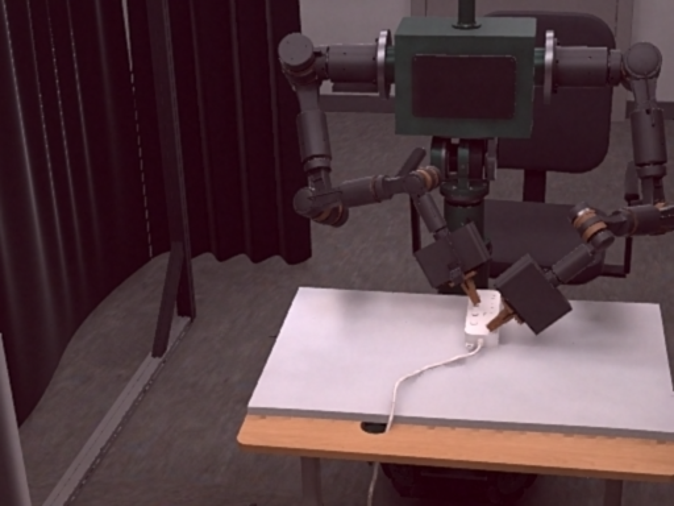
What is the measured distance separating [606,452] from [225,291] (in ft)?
7.715

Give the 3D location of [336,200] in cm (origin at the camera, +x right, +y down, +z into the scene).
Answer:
(-0.1, -11.8, 271.2)

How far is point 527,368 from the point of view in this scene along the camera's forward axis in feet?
7.853

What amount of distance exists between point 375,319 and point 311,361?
0.221 metres

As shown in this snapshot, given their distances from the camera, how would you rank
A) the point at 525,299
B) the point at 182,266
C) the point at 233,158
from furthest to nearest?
the point at 233,158, the point at 182,266, the point at 525,299

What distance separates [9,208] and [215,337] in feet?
2.978

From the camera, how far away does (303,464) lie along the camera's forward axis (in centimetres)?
240.5

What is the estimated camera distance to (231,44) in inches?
165.61

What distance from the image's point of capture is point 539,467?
2.128m

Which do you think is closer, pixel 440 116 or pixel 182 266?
pixel 440 116

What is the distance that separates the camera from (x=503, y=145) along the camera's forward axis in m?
3.672

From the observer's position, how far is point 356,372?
94.55 inches

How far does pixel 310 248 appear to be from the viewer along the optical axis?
4471 millimetres

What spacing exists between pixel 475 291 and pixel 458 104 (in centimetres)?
47.2

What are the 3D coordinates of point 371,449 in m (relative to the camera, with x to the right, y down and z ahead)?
(0.064, 0.359, 2.187)

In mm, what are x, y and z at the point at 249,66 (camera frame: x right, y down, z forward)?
(-303, -645, 4150)

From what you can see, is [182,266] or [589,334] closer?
[589,334]

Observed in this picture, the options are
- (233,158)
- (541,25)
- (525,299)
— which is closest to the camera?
(525,299)

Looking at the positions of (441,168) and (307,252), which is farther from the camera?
(307,252)

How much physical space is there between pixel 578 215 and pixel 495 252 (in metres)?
0.957

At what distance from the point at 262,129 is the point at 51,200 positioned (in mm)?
875

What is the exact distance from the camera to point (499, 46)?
269.9cm

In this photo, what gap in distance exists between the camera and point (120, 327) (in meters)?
4.103
